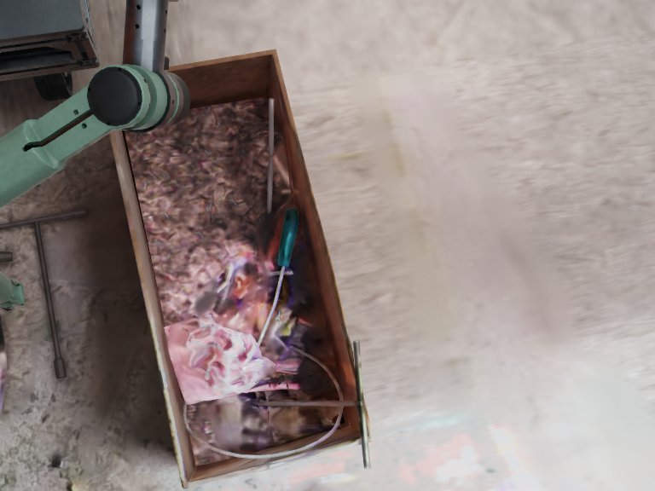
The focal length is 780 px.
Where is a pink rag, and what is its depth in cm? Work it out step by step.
Position in the image: (205, 376)
Edges: (220, 326), (231, 397)
Span in pixels = √((231 - 220)² + (397 - 326)²) = 72 px
Real span ≈ 11.2 cm
Distance from the camera = focal length · real span / span in pixels = 780 · 11.2 / 72 = 121.3 cm
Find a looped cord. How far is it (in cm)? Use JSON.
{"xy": [325, 436], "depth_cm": 114.6}
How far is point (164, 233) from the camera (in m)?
1.282
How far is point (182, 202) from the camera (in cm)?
129.6
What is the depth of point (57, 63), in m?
1.113
